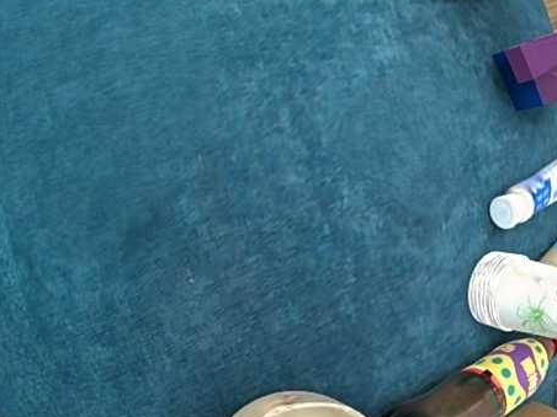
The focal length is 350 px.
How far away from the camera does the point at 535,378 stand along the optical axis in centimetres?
23.8

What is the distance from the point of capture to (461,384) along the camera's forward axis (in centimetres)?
24.9

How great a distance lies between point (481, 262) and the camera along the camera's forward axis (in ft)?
0.961

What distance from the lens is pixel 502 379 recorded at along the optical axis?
237mm

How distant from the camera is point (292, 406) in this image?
176mm

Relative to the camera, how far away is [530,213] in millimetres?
279

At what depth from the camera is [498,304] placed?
0.844 feet
